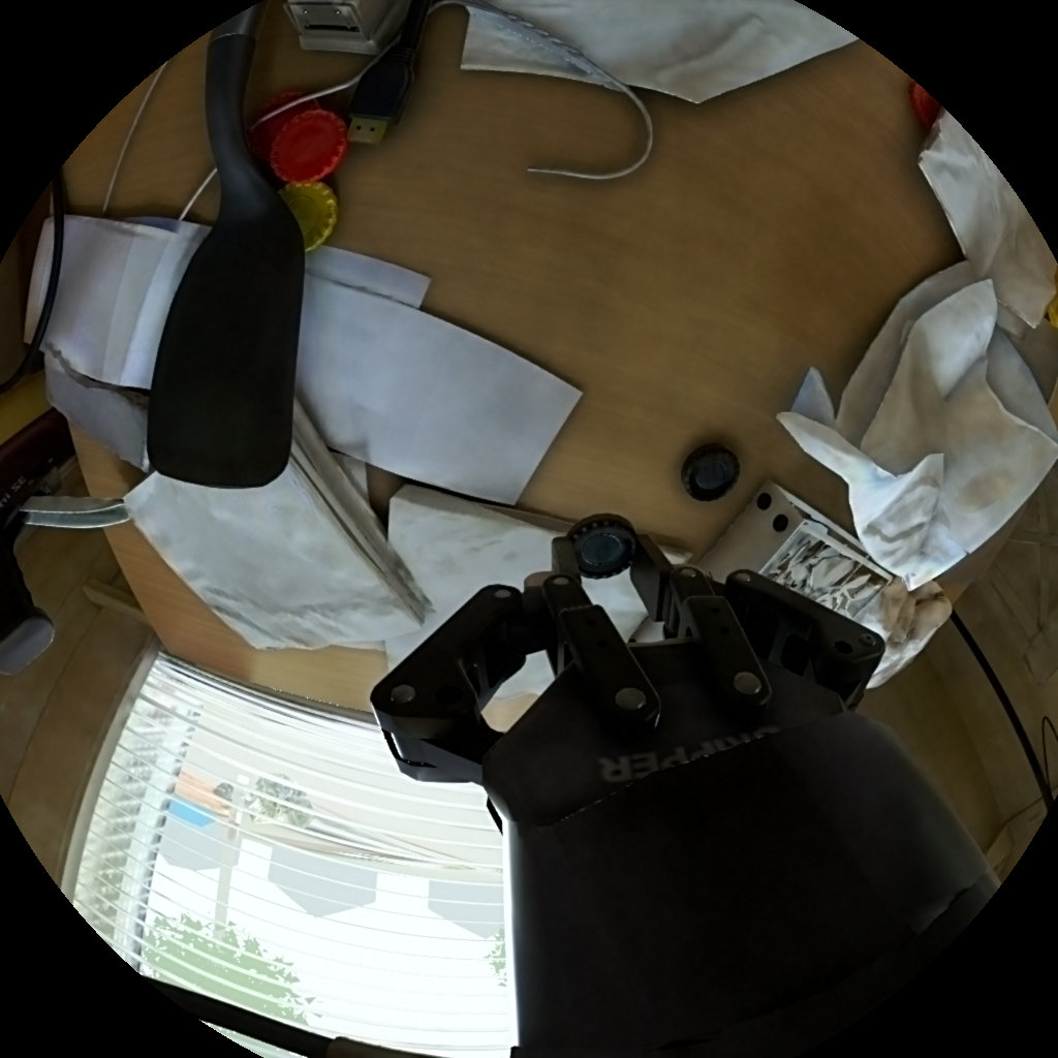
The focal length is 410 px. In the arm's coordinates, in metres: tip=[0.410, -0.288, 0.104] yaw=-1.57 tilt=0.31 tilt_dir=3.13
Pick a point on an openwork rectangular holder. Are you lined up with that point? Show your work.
Openwork rectangular holder: pixel (771, 533)
Spot straight below the gripper: (586, 500)
Error right in the image ≈ 0.095 m
Error up in the image ≈ -0.003 m
Image right, in the arm's axes = (cos(yaw), sin(yaw)) = (cos(-1.57), sin(-1.57)) = (0.001, -1.000)
Image up, in the arm's axes = (-sin(yaw), cos(yaw)) = (1.000, 0.001)
Move = error right · image right + error up · image up = 0.095 · (0.001, -1.000) + (-0.003) · (1.000, 0.001) = (-0.003, -0.095) m
New position = tip + move = (0.410, -0.288) + (-0.003, -0.095) = (0.407, -0.383) m
Distance to move = √((-0.003)² + (-0.095)²) = 0.095 m
Lined up (within 0.02 m)? 0.095 ≥ 0.02, so no
